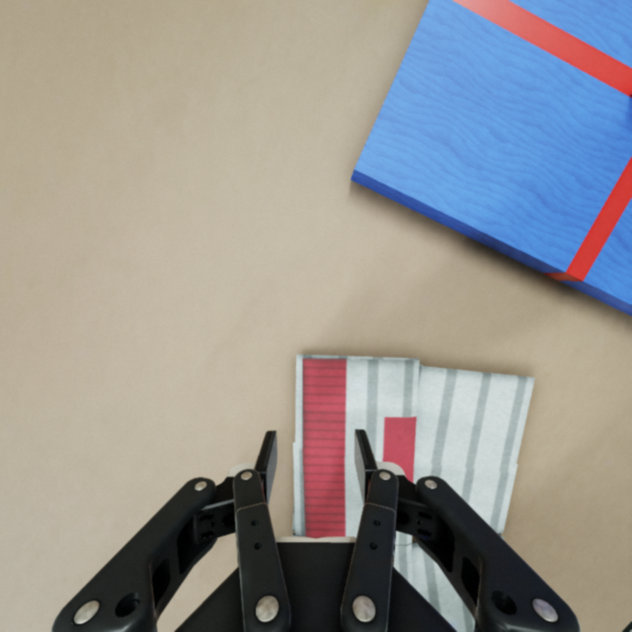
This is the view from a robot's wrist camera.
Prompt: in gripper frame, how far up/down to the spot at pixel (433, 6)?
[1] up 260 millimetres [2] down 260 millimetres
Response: 1

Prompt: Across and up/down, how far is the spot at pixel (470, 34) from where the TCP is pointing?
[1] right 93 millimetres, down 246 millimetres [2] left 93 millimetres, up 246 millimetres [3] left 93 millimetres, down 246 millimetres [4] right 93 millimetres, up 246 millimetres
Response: 4

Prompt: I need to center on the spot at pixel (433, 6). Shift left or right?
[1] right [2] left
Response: 1

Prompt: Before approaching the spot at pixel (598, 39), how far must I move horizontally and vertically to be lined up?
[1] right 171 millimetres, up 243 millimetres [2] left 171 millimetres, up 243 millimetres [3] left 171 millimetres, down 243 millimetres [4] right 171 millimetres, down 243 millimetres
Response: 1

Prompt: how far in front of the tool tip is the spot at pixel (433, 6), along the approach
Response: 33 millimetres

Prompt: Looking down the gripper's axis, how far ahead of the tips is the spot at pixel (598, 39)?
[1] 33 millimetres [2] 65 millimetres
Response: 1

